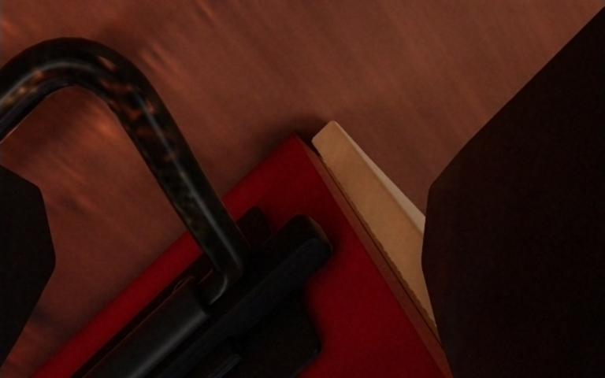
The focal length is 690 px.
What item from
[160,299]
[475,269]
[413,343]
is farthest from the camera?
[160,299]

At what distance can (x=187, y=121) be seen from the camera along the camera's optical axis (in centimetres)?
16.1

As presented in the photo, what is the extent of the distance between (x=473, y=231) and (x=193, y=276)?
101 mm

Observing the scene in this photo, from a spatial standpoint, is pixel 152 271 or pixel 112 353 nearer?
pixel 112 353

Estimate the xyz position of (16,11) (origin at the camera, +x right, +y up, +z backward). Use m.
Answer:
(-0.058, 0.036, -0.140)

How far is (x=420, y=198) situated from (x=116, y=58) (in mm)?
103

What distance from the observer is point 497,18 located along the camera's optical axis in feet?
0.56

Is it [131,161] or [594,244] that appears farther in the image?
[131,161]

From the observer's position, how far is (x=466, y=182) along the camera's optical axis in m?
0.07

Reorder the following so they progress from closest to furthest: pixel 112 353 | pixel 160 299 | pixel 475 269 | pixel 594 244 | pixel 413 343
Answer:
pixel 594 244 → pixel 475 269 → pixel 413 343 → pixel 112 353 → pixel 160 299

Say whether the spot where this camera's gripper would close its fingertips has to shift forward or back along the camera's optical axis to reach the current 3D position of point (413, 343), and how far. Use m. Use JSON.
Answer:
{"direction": "forward", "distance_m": 0.018}

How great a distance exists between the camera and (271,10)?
154mm

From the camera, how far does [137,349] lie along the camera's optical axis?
0.13 meters

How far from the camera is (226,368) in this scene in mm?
126

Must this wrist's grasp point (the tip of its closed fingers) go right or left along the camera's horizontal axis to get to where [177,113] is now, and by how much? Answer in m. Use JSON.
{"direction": "left", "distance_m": 0.021}

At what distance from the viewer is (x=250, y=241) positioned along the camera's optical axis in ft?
0.48

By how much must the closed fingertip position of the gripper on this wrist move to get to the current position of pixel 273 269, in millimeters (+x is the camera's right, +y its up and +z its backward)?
(3, -10, -39)

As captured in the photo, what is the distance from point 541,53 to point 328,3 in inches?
2.40

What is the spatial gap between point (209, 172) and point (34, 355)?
68 mm

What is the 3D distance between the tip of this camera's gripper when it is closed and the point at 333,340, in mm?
39

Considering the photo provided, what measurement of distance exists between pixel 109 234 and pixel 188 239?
0.02m

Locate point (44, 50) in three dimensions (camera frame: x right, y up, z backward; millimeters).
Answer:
(-41, 22, -111)

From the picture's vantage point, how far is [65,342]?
18.0cm

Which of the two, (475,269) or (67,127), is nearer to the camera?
(475,269)

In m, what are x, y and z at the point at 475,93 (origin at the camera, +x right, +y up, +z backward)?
(0.045, 0.025, -0.180)

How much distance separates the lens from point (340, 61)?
0.17 m

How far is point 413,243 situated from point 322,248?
17mm
